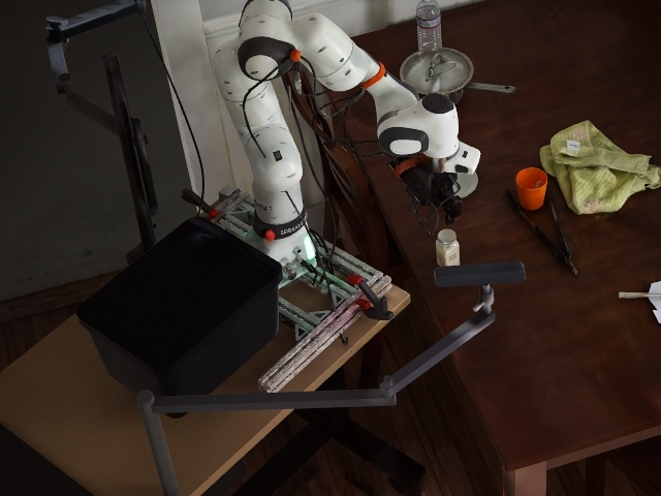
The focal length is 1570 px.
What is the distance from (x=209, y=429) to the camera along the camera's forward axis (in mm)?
3441

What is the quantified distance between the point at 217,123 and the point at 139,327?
4.059 ft

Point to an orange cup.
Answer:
[526, 188]

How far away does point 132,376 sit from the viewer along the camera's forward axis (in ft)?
11.198

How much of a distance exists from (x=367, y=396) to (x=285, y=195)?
664mm

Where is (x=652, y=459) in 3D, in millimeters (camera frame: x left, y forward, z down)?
(-753, 3667, 495)

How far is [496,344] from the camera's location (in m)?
3.564

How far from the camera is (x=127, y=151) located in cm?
355.5

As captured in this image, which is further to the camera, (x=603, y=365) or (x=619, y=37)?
(x=619, y=37)

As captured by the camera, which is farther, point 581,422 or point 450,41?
point 450,41

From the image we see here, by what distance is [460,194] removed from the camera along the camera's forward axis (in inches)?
153.59

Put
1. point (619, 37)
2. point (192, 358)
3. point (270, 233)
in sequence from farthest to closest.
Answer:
point (619, 37), point (270, 233), point (192, 358)

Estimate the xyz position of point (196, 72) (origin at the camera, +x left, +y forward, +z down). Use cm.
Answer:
(36.9, 431.9, -48.3)

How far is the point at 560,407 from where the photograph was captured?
3.425 metres

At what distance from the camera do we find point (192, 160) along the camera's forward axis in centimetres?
453.3

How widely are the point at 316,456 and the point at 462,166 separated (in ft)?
3.890

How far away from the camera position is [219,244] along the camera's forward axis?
11.494ft

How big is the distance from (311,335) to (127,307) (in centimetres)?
43.6

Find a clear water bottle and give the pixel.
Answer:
(429, 26)

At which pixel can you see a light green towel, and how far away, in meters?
(596, 178), 3.835 meters

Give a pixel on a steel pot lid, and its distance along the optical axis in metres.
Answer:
(452,68), 4.107 metres
